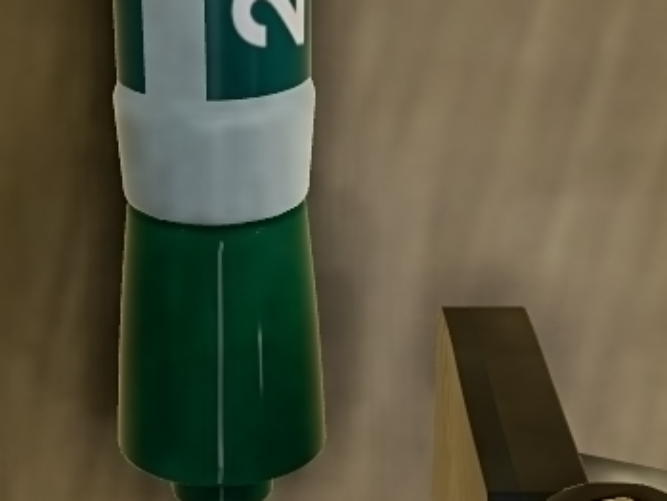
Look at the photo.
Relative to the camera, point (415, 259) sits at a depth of 0.185 m.
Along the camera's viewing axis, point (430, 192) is 0.182 m out.
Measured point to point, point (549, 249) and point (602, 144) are 0.011 m apart.
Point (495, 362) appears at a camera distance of 0.161 m.
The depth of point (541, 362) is 0.161 m.
